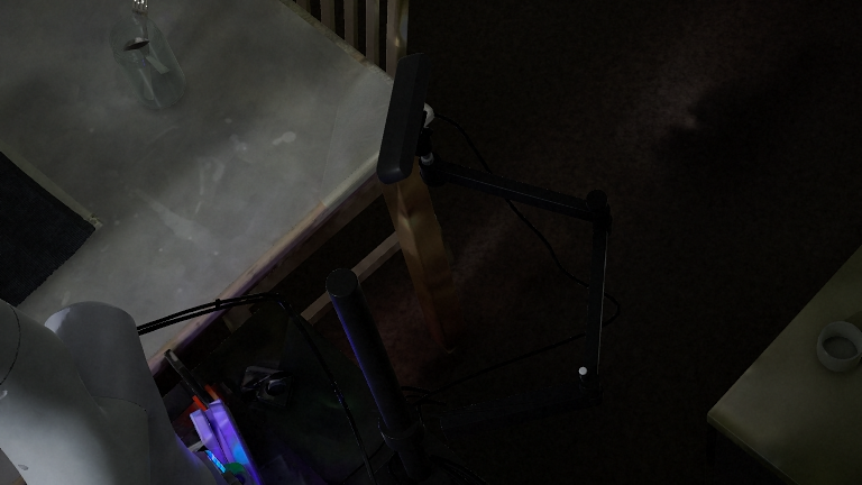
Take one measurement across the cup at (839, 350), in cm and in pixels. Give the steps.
True size ≈ 7.2 cm
Opposite edges: (839, 321), (839, 371)
Size in the image = 371 - 321 = 50 px
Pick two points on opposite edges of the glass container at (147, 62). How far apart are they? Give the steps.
True size ≈ 14.4 cm
Opposite edges: (124, 18), (169, 106)
Size in the image = sqrt((169 - 124)^2 + (106 - 18)^2) = 99 px
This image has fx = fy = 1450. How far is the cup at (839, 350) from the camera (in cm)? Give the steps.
Depth = focal length * true size / size in the image = 1450 * 7.2 / 50 = 208.8 cm
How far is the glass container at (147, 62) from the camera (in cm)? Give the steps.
Depth = focal length * true size / size in the image = 1450 * 14.4 / 99 = 210.9 cm
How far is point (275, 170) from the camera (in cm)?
202.3
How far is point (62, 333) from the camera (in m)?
1.454
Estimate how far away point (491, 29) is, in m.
3.022
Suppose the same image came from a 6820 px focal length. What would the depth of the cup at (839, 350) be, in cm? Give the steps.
Depth = focal length * true size / size in the image = 6820 * 7.2 / 50 = 982.1 cm
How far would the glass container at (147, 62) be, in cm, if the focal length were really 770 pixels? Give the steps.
Depth = focal length * true size / size in the image = 770 * 14.4 / 99 = 112.0 cm
